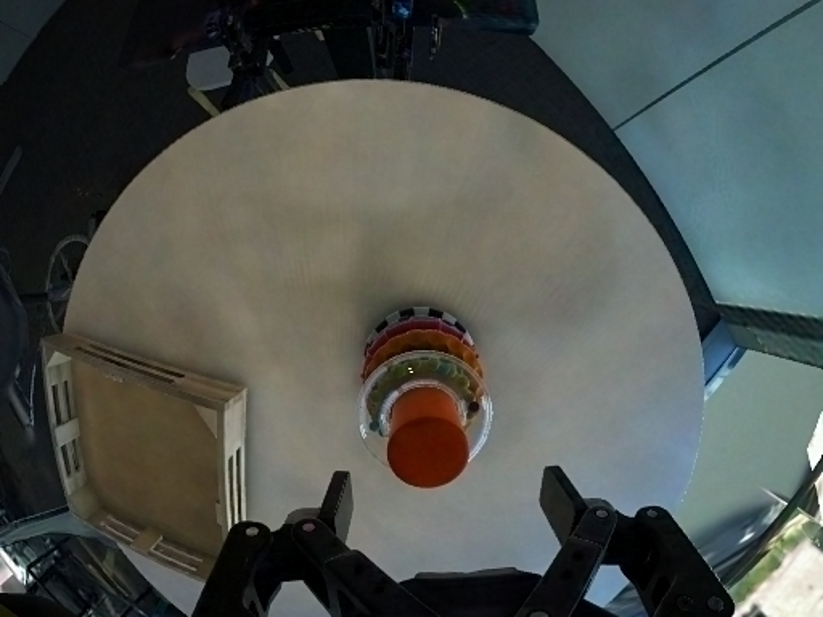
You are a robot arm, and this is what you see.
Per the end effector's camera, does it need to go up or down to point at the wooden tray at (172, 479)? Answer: Down
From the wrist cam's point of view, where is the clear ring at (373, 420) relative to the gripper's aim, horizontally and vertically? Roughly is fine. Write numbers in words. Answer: Left four centimetres; up one centimetre
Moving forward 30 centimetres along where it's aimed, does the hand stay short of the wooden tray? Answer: No
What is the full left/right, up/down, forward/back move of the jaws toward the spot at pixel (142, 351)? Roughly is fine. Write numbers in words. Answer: Left thirty-three centimetres; up one centimetre; forward twenty centimetres
